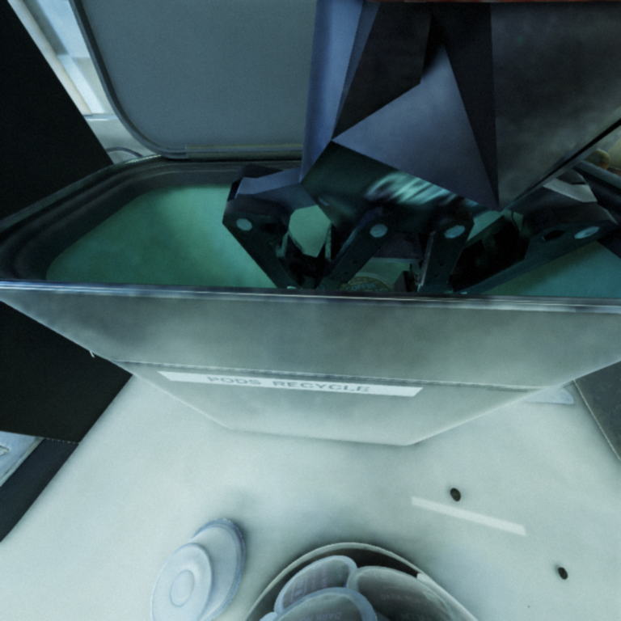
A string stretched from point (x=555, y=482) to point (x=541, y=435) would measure 3.8cm.
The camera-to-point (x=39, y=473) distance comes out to 19.2cm.
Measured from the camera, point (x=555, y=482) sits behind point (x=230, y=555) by 3.3cm.
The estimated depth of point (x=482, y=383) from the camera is 7.9cm.
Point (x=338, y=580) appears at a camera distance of 11.8cm.
